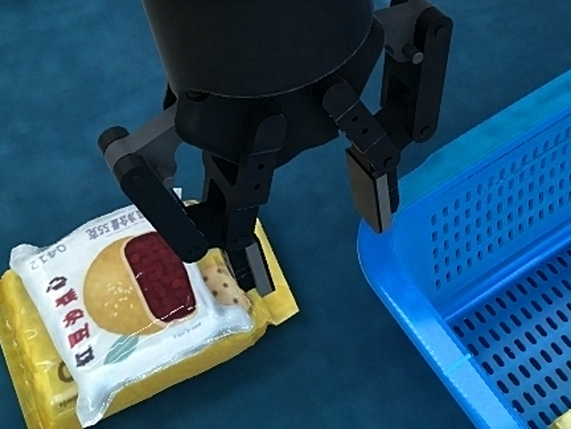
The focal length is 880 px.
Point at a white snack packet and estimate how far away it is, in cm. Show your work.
Pixel: (105, 281)
Endpoints: (79, 226), (164, 368)
Size in pixels = √((164 - 79)² + (368 - 226)²) = 165 px
Actual size ≈ 8.6 cm
Distance = focal length × actual size / size in pixels = 880 × 8.6 / 165 = 45.9 cm
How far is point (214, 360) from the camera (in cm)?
47.7
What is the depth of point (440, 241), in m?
0.458
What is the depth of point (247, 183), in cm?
31.8
